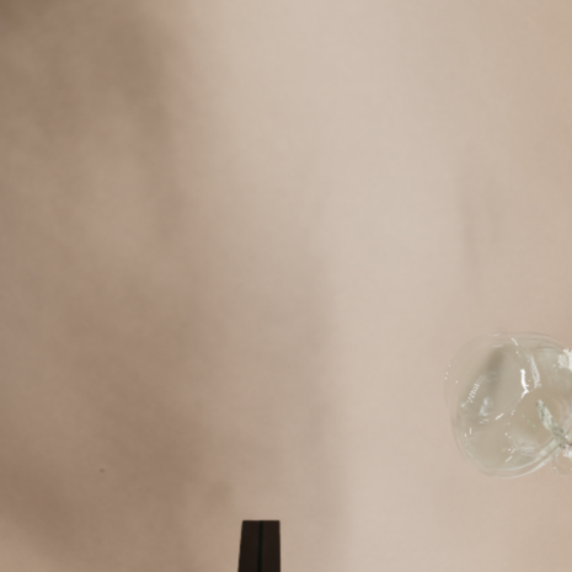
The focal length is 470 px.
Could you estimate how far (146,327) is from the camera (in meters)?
0.238

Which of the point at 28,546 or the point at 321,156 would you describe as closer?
the point at 321,156

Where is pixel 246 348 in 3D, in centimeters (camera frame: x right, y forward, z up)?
(-2.1, 24.2, -3.3)

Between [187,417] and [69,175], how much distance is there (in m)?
0.147

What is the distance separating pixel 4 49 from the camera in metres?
0.208

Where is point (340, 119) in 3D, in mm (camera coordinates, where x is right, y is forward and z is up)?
(27, 225, 84)

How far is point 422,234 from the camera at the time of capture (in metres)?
0.237

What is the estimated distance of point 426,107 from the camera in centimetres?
22.6

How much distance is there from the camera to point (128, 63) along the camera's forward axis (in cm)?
21.5

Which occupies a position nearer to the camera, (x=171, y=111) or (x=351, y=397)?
(x=171, y=111)

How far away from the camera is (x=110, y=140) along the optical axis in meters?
0.221

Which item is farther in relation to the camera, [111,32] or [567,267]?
[567,267]

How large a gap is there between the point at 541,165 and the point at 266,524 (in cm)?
23.3

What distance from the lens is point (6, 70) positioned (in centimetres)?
21.0

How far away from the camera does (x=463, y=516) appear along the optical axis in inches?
10.56

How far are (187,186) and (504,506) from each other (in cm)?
28.4

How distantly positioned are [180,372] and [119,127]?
5.26 inches
